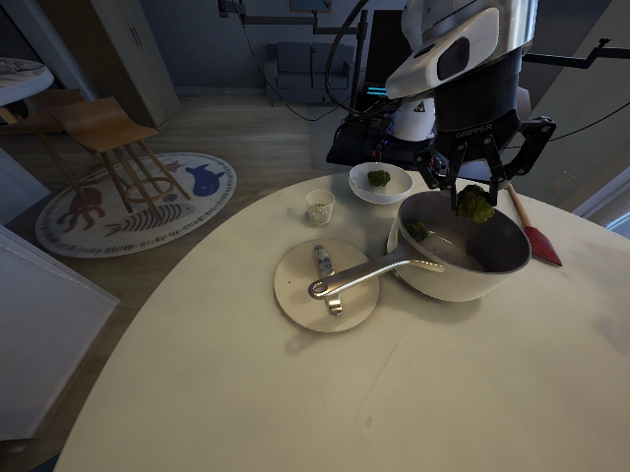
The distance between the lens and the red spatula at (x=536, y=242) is 45.7 centimeters.
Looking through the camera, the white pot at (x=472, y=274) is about 27.9 centimeters away.
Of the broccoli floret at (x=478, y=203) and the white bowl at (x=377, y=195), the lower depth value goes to the broccoli floret.
